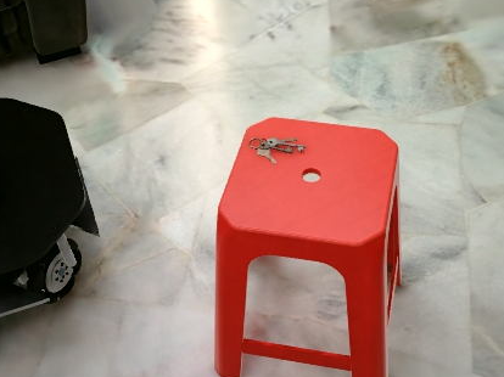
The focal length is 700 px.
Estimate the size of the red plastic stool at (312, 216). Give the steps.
Actual size ≈ 45.5 cm
Edges: (295, 362), (324, 123)
Apparent size = √((324 − 295)² + (362 − 123)²) = 241 px
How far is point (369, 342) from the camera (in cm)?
125.0
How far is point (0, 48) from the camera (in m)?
2.06
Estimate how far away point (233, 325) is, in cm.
129.6
